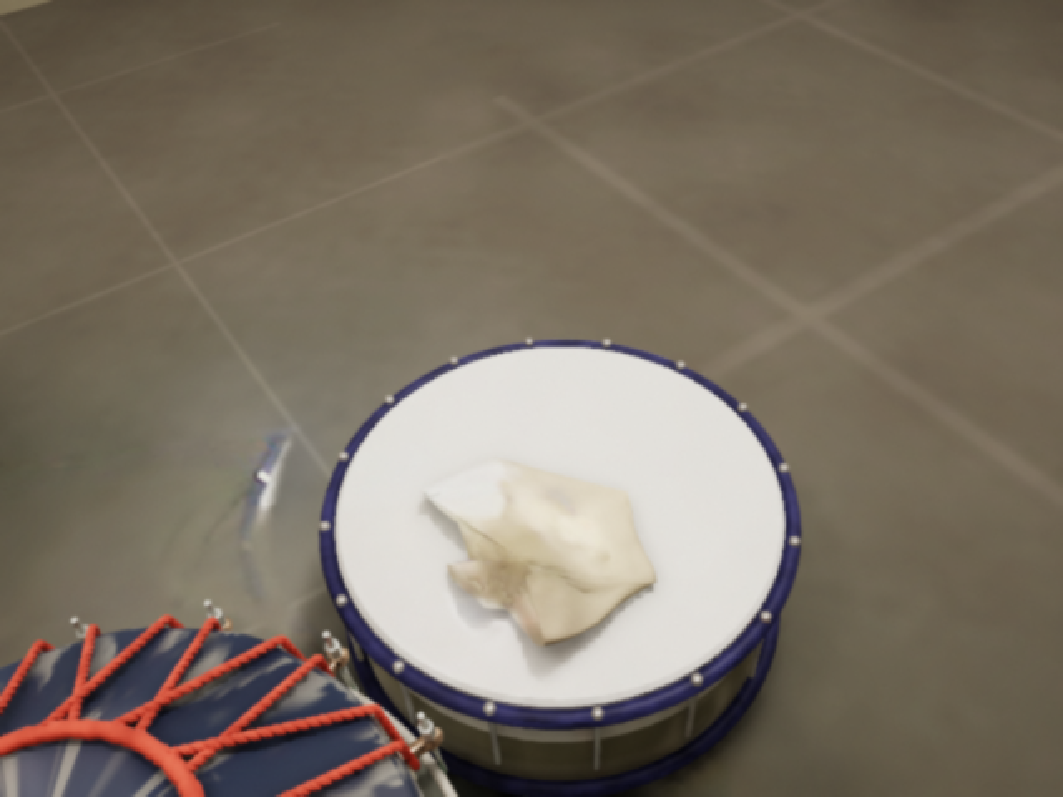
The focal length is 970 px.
Input: How wide must the gripper open to fit around the cream cloth?
Output: Something like 16.0 cm.
